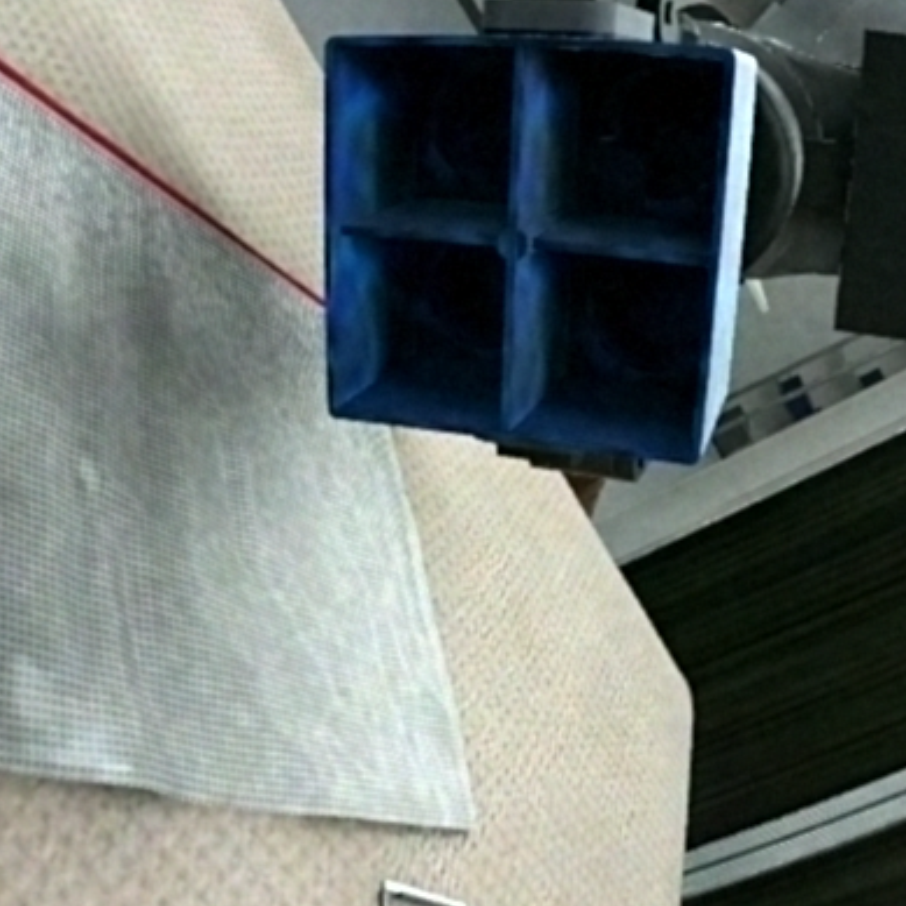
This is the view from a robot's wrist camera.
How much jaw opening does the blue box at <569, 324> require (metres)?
I'd put it at 0.066 metres.

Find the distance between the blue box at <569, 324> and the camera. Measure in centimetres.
18.9 centimetres.

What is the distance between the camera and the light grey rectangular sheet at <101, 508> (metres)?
Its depth is about 0.278 metres.

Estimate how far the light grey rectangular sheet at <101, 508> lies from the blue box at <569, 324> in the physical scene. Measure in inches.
My estimate is 6.5 inches.

